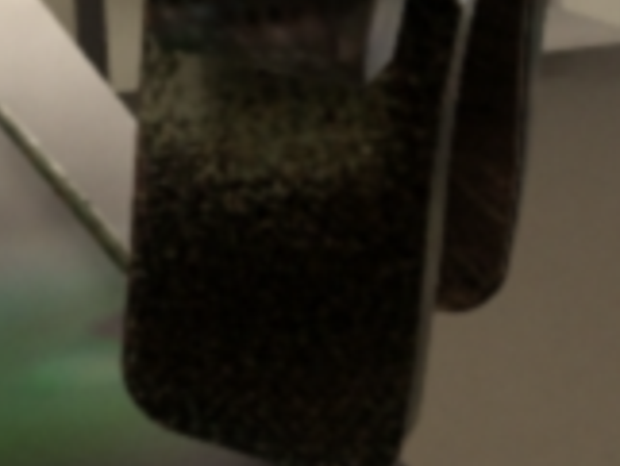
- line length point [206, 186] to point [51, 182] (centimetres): 22
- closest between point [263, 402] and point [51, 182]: point [263, 402]
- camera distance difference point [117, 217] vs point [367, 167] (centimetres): 21
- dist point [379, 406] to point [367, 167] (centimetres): 2
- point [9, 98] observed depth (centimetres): 41
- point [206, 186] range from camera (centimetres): 10
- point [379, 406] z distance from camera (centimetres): 10
